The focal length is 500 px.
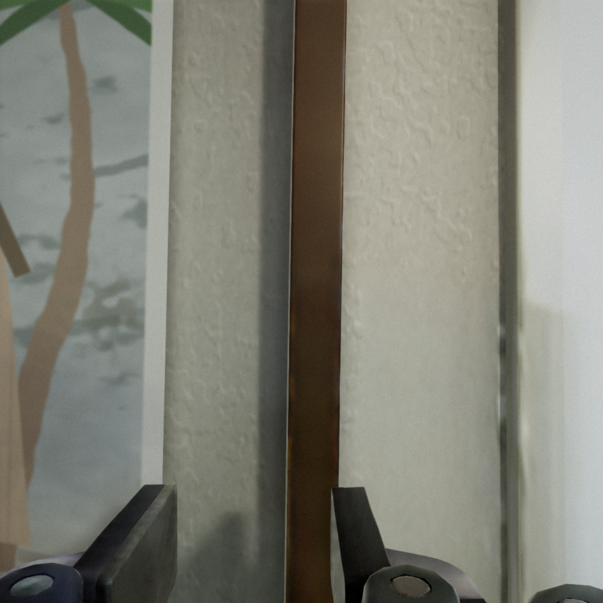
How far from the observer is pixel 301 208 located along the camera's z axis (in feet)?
0.507

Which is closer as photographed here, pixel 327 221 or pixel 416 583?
pixel 416 583

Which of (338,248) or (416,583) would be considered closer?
(416,583)

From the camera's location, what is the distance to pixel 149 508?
0.093 m

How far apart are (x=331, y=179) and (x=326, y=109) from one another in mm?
22

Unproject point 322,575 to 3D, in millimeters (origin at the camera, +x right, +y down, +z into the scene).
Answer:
(7, 84, 155)

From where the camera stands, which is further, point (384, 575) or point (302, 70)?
point (302, 70)

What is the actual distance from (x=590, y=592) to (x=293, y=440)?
0.331ft

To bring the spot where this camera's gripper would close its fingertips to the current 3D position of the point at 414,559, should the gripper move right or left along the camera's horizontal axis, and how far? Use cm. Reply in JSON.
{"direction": "right", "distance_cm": 2.8}

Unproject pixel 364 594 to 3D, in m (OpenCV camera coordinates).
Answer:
(0.008, 0.037, 0.063)

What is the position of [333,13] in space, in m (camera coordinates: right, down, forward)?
(0.010, -0.089, 0.155)

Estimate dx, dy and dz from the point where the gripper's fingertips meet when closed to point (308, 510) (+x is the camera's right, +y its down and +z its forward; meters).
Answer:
(0.012, 0.015, 0.046)

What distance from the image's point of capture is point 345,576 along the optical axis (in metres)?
0.071

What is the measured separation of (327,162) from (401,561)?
0.113m

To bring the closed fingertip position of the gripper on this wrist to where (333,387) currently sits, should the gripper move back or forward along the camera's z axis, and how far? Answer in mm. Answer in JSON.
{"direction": "forward", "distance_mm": 46}

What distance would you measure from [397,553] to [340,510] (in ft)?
0.047

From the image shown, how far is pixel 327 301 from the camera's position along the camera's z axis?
15.5 centimetres

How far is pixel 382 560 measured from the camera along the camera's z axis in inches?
2.94

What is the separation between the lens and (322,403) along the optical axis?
0.507 ft

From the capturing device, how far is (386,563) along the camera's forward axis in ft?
0.242

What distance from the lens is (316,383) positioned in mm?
155

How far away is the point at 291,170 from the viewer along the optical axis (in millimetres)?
158

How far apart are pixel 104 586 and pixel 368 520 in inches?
1.72

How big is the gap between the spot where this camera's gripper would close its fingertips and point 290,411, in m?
0.048
